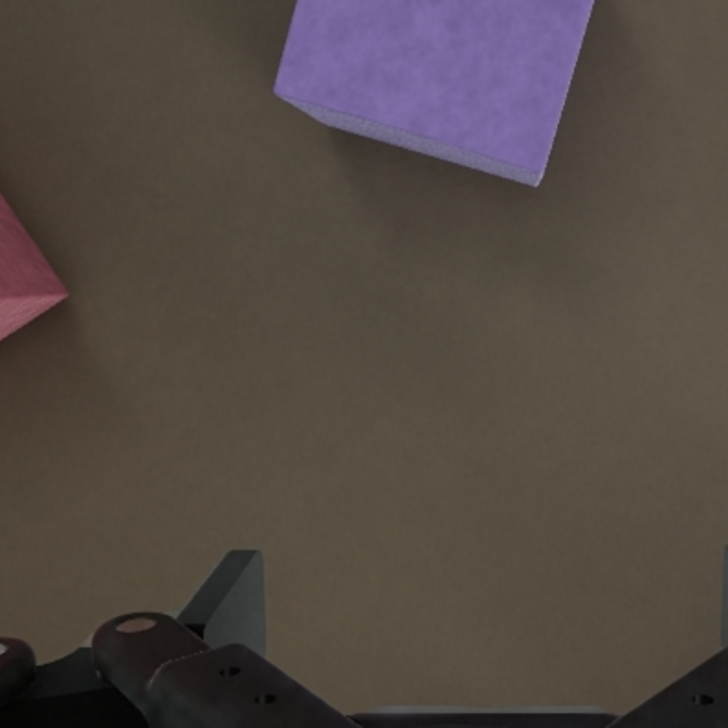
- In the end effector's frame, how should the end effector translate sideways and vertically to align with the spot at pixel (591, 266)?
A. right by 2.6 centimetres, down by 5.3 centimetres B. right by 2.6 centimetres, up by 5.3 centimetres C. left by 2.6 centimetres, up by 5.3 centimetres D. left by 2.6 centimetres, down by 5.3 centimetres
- B
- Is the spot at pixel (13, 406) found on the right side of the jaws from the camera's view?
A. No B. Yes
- A
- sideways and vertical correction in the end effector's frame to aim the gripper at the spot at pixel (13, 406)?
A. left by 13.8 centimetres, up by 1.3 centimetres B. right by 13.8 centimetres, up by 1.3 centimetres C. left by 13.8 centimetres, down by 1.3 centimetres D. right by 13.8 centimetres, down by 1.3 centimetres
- A
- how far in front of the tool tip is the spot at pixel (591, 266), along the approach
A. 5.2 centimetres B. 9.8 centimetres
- B
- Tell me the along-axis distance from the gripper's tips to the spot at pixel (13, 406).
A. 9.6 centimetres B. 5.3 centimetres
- A
